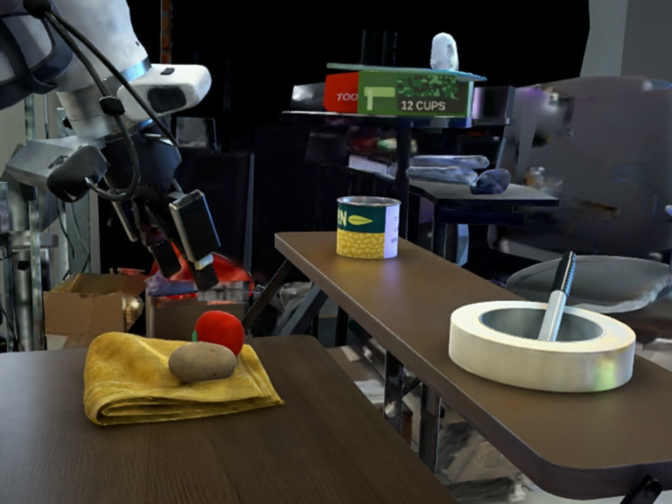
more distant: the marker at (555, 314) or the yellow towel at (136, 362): yellow towel
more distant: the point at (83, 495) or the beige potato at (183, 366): beige potato at (183, 366)
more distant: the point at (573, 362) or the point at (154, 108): point at (154, 108)
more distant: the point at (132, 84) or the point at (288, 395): point at (288, 395)
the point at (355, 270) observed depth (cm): 75
